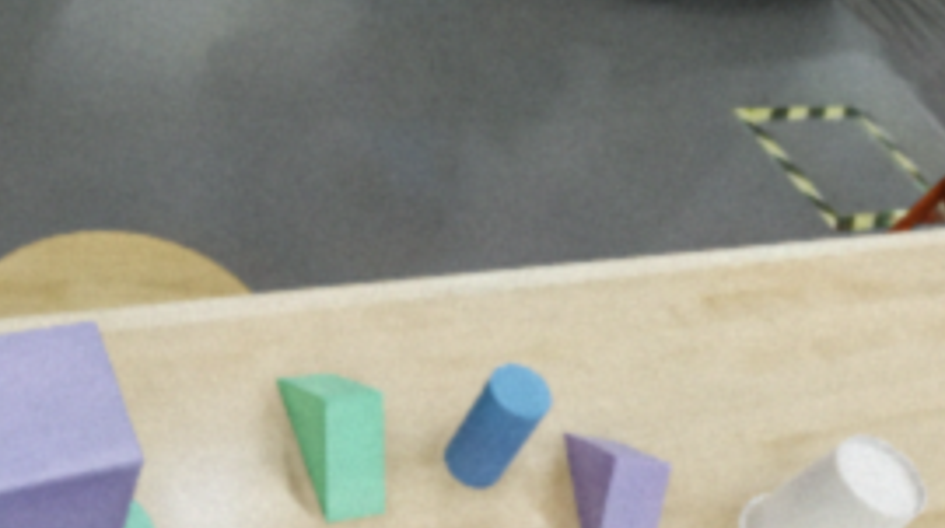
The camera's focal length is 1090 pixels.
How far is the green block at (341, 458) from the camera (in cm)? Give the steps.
Physical size: about 9.0 cm
Edge pixels: (328, 374), (352, 520)
Size in pixels = sqrt((352 - 328)^2 + (520 - 374)^2) = 148 px
Depth = focal length * physical size / size in pixels = 1090 * 9.0 / 148 = 66.3 cm
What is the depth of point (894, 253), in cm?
95.1
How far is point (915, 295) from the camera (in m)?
0.92
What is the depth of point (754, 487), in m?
0.74
